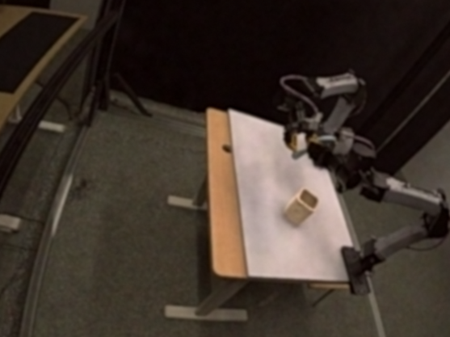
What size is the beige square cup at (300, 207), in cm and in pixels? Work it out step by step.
Actual size ≈ 12.8 cm
Edge pixels: (289, 220), (313, 194)
Size in pixels = √((313 − 289)² + (220 − 194)²) = 35 px
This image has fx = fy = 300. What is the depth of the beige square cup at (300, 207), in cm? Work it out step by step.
Distance = focal length × actual size ÷ size in pixels = 300 × 12.8 ÷ 35 = 109.7 cm
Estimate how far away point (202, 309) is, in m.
1.29
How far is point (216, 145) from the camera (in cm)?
117.0
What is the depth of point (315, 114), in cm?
94.7
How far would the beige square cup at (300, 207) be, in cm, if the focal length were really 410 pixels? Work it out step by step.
Distance = focal length × actual size ÷ size in pixels = 410 × 12.8 ÷ 35 = 149.9 cm
